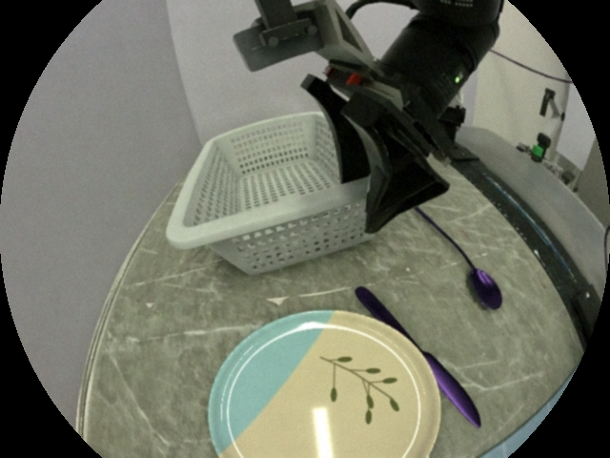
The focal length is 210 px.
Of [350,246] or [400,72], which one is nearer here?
[400,72]

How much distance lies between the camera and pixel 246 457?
0.329 feet

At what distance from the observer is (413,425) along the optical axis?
10.8 centimetres

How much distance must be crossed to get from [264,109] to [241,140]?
317mm

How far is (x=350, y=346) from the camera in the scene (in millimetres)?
178

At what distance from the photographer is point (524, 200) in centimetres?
28.8

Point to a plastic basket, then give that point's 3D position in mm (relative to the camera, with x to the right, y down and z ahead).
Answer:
(233, 182), at (-144, -94, 404)

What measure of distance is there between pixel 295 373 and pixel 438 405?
0.136 meters

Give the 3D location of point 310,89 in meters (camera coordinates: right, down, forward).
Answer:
(0.004, -0.095, 0.122)

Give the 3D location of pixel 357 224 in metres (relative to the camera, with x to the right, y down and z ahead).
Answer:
(0.061, -0.005, 0.239)

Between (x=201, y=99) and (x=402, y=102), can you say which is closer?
(x=402, y=102)

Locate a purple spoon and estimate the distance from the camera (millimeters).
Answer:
(492, 295), 179 millimeters

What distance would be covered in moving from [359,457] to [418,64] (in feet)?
0.933

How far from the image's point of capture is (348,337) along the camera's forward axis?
0.185 meters

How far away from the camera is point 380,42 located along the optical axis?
19.50 inches

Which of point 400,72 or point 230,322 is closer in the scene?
point 400,72

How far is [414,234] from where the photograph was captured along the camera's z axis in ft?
0.908

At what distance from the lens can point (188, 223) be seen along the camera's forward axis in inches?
7.28

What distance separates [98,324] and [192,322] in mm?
228
